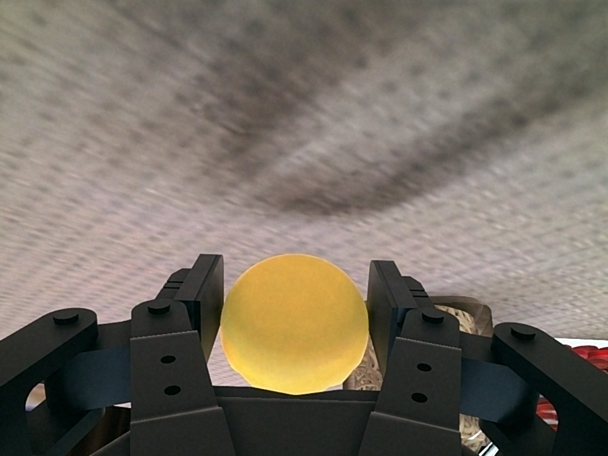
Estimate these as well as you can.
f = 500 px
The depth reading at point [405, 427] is 66 mm.
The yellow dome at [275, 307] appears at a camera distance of 145 mm.
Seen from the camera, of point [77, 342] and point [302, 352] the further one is point [302, 352].
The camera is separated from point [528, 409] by 107 mm.
